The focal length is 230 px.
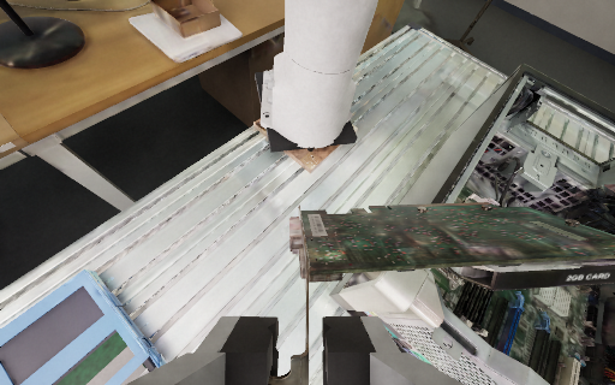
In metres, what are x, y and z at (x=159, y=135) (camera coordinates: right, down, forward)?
(-0.913, -0.351, 1.388)

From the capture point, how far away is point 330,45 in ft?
0.890

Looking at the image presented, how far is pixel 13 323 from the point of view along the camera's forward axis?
0.819ft

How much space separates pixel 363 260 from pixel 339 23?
27.0 cm

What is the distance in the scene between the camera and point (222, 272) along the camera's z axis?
13.24 inches

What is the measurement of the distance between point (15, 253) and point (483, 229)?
1669 millimetres

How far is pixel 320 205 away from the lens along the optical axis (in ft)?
1.301

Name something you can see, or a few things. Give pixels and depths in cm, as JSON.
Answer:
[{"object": "white slab", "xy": [185, 49], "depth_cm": 63.3}, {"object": "stand", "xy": [17, 52], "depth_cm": 53.1}, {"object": "graphics card", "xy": [505, 252], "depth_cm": 9.2}]

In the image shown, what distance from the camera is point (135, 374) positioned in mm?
245

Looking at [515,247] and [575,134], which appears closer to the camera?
[515,247]

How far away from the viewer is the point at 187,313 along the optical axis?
0.297 m

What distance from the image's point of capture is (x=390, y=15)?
1.133m

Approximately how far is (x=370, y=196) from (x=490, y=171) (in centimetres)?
24.9

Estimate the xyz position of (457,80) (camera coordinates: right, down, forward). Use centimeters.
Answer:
(42.2, -31.7, 63.7)

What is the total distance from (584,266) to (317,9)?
0.947ft

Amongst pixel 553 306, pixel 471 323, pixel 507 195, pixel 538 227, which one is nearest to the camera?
pixel 538 227

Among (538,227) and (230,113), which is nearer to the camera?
(538,227)

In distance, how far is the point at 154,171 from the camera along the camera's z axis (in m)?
1.275
